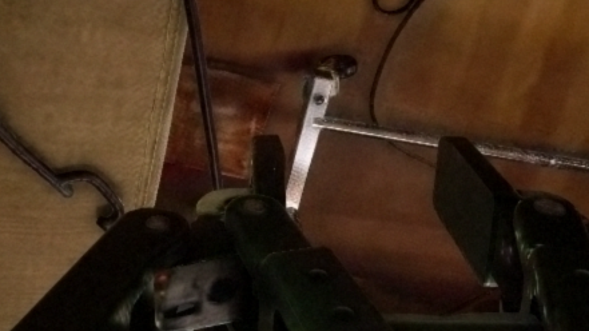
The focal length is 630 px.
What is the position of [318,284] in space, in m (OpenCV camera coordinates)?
(0.003, 0.017, 0.096)

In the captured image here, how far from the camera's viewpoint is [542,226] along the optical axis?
4.81 inches

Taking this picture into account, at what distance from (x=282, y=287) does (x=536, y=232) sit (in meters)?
0.05

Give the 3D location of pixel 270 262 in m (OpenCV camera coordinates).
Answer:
(-0.004, 0.015, 0.101)

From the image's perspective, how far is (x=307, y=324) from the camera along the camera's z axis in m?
0.09

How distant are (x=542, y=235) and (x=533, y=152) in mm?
723

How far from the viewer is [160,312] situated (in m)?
0.12

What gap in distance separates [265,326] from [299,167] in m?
0.66

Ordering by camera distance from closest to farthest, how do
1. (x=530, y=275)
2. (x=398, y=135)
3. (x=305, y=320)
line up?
1. (x=305, y=320)
2. (x=530, y=275)
3. (x=398, y=135)

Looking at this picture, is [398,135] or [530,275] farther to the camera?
[398,135]

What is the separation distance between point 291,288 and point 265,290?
11 mm

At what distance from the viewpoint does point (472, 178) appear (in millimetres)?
150

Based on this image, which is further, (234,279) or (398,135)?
(398,135)

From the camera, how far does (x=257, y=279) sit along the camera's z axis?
10.8 cm

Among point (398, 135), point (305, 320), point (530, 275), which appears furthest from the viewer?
point (398, 135)

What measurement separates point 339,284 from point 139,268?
3.4 centimetres

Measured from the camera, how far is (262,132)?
836mm

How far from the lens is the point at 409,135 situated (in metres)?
0.76

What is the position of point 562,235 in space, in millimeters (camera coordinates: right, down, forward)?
(48, 12, 119)

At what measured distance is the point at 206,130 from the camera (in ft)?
1.16

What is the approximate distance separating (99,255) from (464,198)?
88 millimetres

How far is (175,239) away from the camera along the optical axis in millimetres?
114
